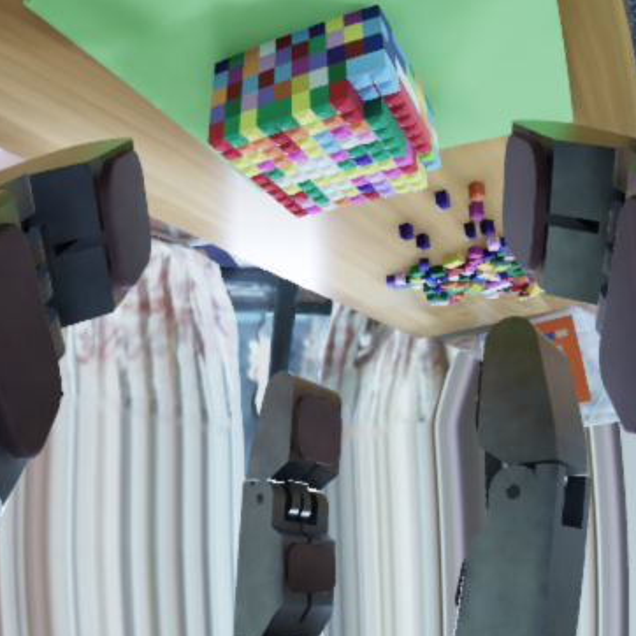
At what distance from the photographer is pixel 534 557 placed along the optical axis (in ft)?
0.49

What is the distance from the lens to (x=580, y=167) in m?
0.10

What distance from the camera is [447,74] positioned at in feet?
0.83

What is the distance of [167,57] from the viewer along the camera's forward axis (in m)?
0.24

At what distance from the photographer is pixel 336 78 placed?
209 mm

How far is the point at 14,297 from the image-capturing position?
6.8 cm

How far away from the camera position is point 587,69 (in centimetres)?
24.7

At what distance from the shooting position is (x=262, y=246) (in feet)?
1.50

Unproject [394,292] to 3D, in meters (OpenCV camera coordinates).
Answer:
(0.077, -0.026, 0.570)

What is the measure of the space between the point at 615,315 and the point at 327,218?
34.8 cm

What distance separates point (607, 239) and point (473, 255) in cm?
36.6

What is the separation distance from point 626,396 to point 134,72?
0.25 m

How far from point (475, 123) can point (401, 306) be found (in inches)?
13.23

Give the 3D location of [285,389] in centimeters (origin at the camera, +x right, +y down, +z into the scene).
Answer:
(-1.5, 3.3, 26.2)

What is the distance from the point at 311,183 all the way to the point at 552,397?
0.15m

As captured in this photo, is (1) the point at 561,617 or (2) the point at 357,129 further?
(2) the point at 357,129

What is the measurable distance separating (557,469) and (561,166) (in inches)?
3.81

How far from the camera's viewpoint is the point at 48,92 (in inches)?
10.04

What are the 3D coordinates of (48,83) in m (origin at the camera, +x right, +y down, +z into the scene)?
(-0.135, -0.118, 0.249)
